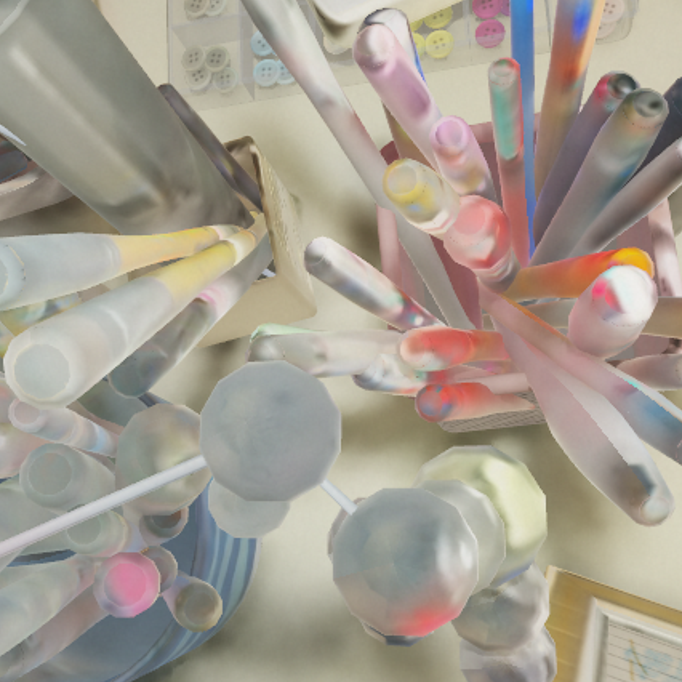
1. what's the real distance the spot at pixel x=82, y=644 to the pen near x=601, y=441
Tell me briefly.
246 millimetres
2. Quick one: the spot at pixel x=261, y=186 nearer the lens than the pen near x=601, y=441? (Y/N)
N
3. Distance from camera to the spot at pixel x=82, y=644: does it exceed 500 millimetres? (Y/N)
N
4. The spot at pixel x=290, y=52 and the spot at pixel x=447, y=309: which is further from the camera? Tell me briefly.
The spot at pixel x=447, y=309 is the farther one.
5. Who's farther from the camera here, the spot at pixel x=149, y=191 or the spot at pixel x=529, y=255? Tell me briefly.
The spot at pixel x=529, y=255 is deeper.
